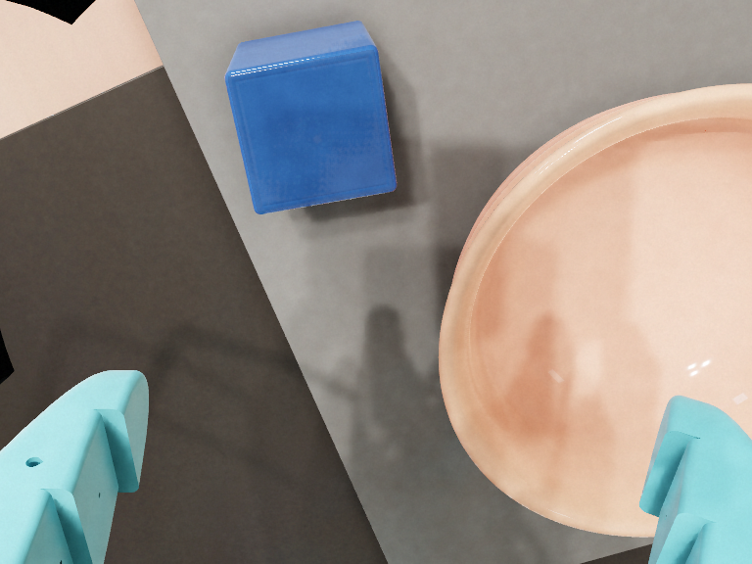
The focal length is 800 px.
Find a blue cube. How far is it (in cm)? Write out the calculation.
Pixel: (336, 124)
Edge pixels: (237, 131), (385, 104)
Size in pixels = sqrt((385 - 237)^2 + (131 - 104)^2) = 150 px
Real size: about 2.8 cm
Depth = focal length * real size / size in pixels = 800 * 2.8 / 150 = 14.9 cm
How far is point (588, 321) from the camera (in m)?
0.202
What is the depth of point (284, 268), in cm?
20.3
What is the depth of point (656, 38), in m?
0.181
